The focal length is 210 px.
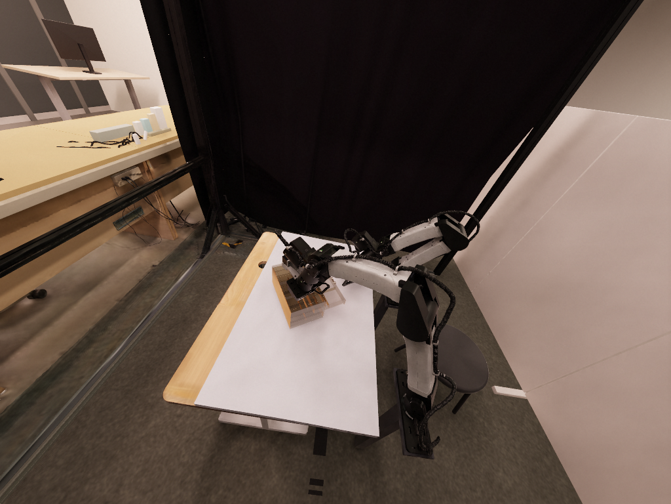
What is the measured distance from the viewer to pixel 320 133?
1.59 meters

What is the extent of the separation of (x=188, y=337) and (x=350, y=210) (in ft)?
5.20

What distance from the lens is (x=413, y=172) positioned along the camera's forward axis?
173.8cm

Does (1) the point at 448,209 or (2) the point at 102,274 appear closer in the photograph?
(2) the point at 102,274

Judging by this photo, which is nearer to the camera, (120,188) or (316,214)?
(120,188)

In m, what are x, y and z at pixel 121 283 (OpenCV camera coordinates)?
(-1.477, 0.219, 1.438)

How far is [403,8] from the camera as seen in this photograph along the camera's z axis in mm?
1072

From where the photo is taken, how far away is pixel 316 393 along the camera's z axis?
2.009ft

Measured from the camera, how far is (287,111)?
145.8cm

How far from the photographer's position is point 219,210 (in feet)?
5.85

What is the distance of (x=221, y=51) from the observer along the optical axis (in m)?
1.31

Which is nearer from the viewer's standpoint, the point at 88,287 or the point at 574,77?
the point at 574,77

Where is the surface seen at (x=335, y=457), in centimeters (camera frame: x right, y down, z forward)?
(-0.2, 96.4, 97.7)

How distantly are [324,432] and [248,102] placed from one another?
208.2cm

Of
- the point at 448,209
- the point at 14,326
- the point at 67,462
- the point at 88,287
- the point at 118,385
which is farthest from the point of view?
the point at 448,209

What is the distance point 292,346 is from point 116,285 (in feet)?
5.02

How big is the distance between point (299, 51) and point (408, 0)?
0.61m

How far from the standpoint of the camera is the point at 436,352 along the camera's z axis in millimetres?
456

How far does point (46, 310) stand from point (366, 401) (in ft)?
6.24

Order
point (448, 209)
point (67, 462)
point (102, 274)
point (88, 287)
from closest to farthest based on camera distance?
point (67, 462) → point (88, 287) → point (102, 274) → point (448, 209)

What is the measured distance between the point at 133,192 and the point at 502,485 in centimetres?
230.2

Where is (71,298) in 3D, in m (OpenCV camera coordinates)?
(-1.658, 0.290, 1.306)

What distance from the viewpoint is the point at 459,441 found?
110.9 cm
